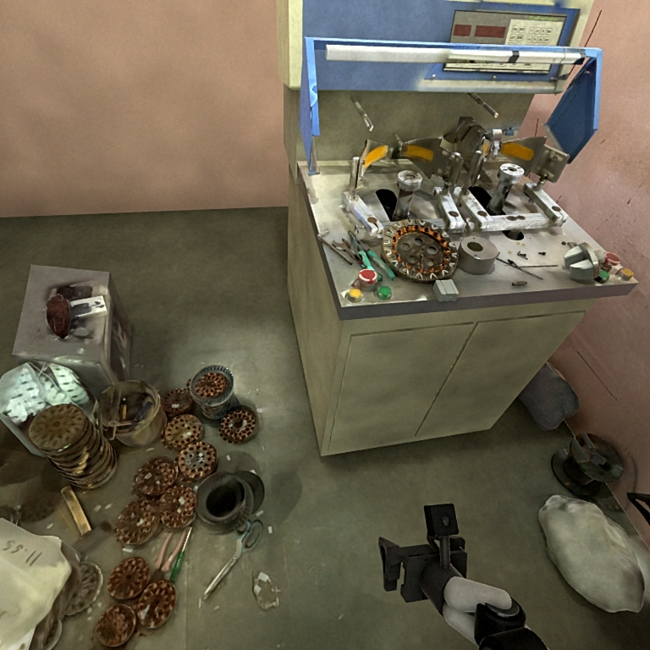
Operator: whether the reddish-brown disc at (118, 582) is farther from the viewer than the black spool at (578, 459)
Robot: no
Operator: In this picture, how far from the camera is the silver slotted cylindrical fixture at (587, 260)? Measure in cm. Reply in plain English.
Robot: Estimated at 84.9cm.
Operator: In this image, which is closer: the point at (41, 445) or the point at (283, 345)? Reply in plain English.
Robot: Closer: the point at (41, 445)
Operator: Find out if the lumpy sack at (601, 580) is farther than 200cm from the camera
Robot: no
